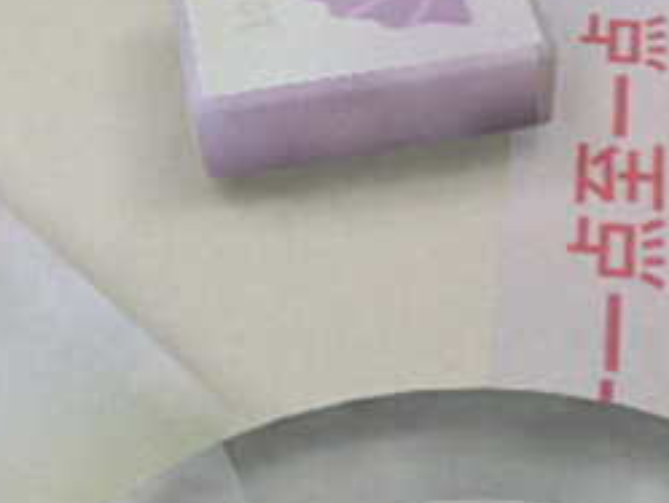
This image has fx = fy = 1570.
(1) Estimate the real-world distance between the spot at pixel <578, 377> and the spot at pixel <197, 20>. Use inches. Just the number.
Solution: 4.1
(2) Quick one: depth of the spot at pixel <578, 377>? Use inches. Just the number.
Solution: 11.0
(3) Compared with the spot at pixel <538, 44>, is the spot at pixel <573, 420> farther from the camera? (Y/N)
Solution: N.
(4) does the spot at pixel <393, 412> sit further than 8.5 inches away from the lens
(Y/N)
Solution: N.
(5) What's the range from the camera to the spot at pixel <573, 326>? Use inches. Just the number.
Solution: 11.3
